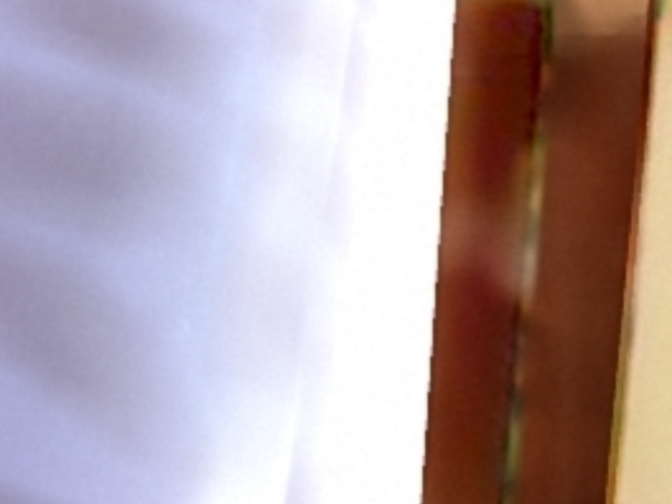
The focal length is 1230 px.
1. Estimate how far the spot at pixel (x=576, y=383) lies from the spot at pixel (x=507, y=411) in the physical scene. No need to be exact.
Roughly 3 cm
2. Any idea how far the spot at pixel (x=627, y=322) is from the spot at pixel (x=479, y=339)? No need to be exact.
Roughly 10 cm
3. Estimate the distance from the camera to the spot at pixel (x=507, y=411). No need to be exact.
Roughly 52 cm
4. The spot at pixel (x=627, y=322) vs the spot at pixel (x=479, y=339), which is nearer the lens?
The spot at pixel (x=627, y=322)
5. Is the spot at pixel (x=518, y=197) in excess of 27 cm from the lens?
Yes
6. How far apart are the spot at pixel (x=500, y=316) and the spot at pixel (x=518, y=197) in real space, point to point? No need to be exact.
Roughly 6 cm
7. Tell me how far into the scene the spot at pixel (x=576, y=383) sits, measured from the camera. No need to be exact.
Roughly 52 cm
